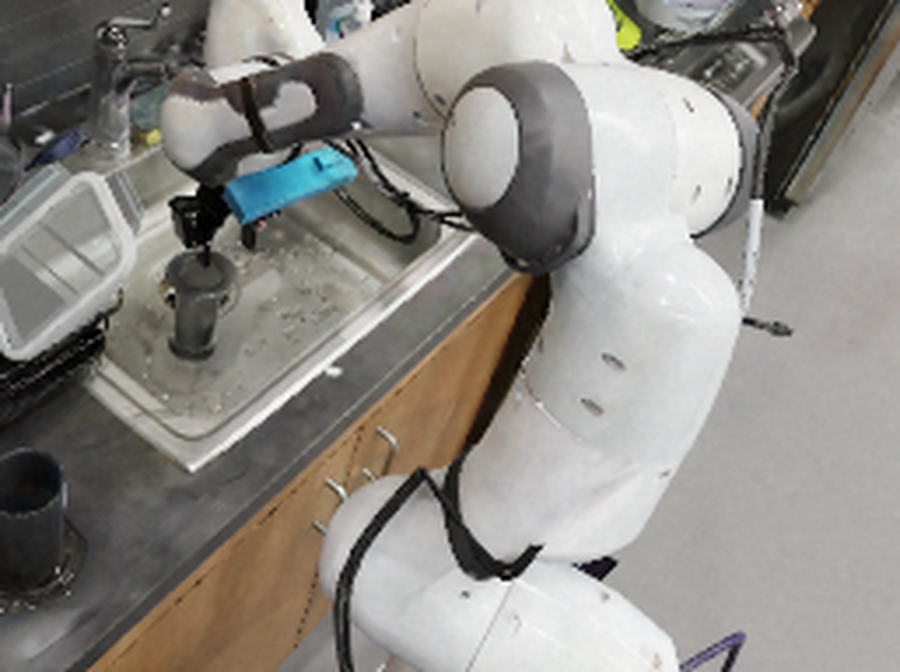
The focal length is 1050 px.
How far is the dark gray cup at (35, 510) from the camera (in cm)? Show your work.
Real size: about 14.1 cm
Opposite edges: (8, 611), (51, 455)
Size in the image = sqrt((51 - 8)^2 + (611 - 455)^2) = 162 px
Distance = focal length * real size / size in the image = 1050 * 14.1 / 162 = 91.4 cm
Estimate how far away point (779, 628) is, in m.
2.06
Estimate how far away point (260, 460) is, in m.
1.07
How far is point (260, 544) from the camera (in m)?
1.22
